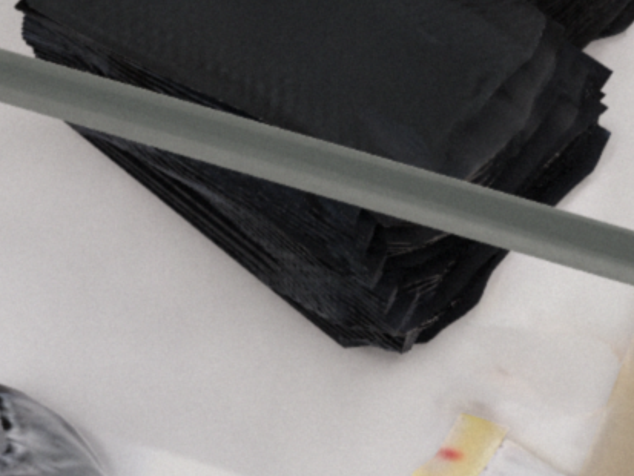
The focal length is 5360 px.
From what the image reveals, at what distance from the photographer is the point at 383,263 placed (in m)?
4.401

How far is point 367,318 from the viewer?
174.33 inches

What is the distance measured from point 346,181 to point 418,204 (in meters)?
0.048

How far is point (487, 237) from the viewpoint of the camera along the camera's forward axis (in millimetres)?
3300

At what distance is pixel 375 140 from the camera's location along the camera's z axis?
14.358 feet

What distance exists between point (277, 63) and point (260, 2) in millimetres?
61

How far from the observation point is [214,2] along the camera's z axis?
4.448 m

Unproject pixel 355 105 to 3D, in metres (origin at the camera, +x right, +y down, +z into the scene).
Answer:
(0.031, -0.109, 4.385)

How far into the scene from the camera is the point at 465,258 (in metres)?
4.444

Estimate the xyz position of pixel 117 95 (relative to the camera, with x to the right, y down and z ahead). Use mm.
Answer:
(-125, -89, 3356)

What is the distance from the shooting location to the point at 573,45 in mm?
4537

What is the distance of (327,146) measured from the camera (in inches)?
130.87

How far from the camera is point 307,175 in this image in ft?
10.884

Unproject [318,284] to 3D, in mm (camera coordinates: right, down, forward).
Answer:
(1, 39, 4452)
